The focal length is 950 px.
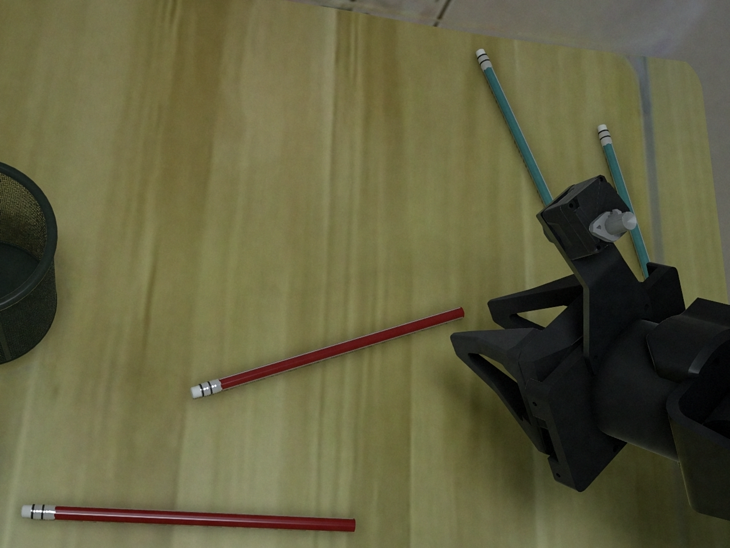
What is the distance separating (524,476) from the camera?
59.4 centimetres

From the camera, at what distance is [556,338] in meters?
0.442

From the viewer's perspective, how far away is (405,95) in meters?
0.688

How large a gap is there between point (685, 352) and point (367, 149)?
0.317 metres

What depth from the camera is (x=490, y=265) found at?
2.129ft

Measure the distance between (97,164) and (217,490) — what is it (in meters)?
0.220

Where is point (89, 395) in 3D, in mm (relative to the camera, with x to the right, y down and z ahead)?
(-158, 70, 547)

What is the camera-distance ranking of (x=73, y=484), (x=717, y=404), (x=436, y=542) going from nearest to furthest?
(x=717, y=404) → (x=73, y=484) → (x=436, y=542)

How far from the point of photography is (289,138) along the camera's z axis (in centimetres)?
64.9

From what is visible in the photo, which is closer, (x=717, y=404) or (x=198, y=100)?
(x=717, y=404)

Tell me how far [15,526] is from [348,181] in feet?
0.977

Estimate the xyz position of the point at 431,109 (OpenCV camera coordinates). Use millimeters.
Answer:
(48, -119, 689)

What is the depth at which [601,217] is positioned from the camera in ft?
1.283

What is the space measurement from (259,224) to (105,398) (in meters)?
0.149

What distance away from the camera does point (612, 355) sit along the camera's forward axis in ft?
1.402

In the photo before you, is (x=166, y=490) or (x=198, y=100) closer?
(x=166, y=490)

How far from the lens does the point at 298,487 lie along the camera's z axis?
0.556 m
